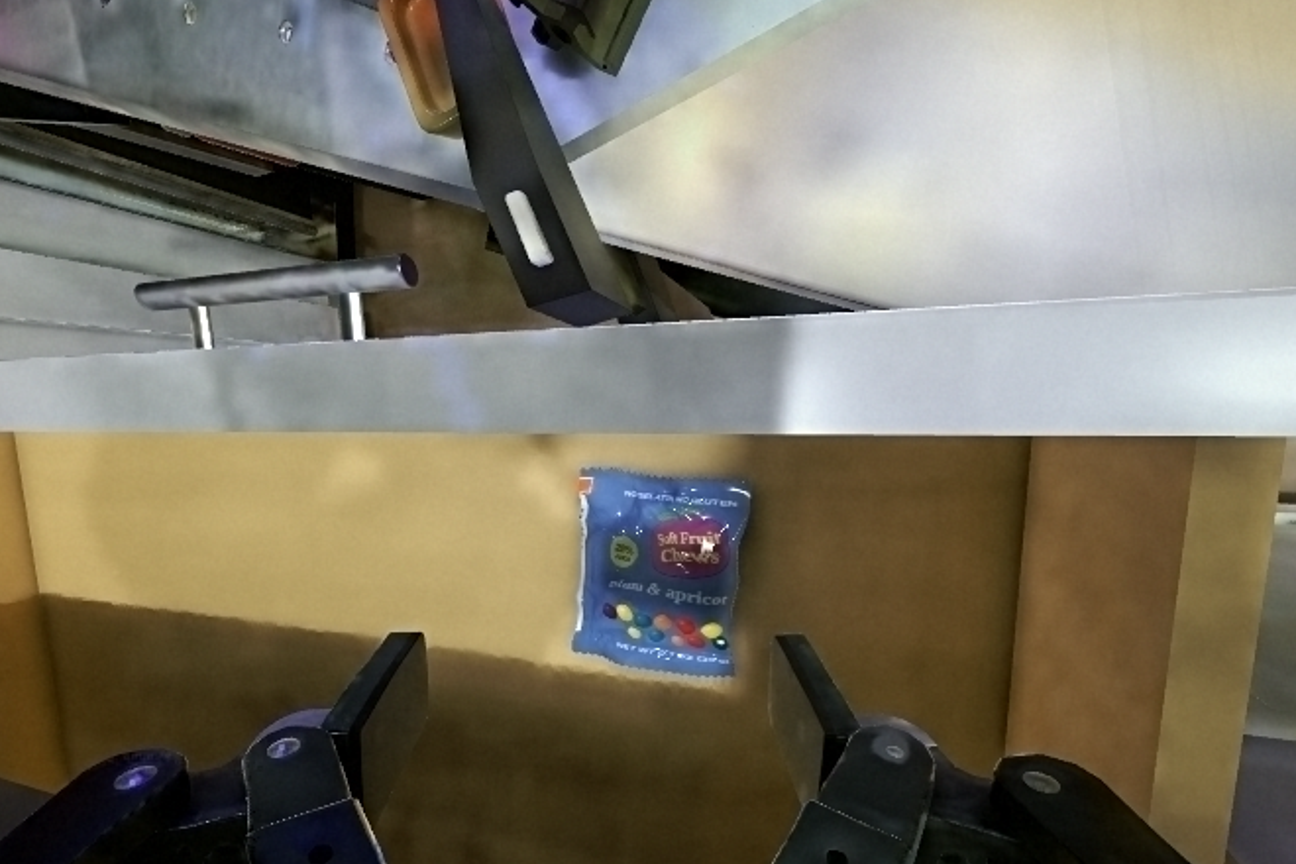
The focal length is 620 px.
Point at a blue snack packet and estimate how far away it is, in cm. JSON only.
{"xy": [656, 588], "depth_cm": 24.0}
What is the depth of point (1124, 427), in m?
0.087
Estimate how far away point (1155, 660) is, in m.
0.120
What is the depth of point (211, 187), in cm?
84.0
